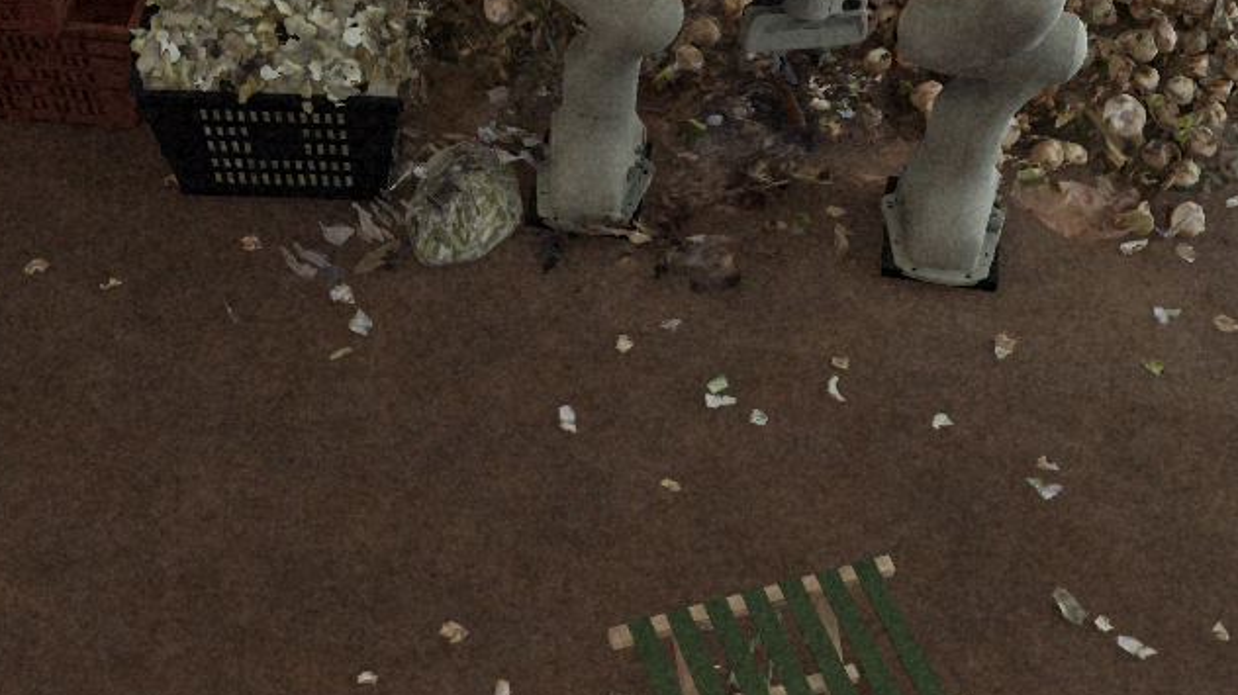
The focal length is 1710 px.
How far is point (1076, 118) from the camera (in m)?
2.751
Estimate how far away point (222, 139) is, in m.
2.495
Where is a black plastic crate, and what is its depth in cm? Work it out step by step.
Position in the image: (375, 122)
Edges: (147, 123), (399, 142)
Size in the image = √((399 - 147)² + (142 - 123)²) = 253 px
Physical size ≈ 36.1 cm
Depth = focal length · physical size / size in the image = 1710 · 36.1 / 253 = 244.0 cm
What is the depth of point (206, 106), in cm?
243.2
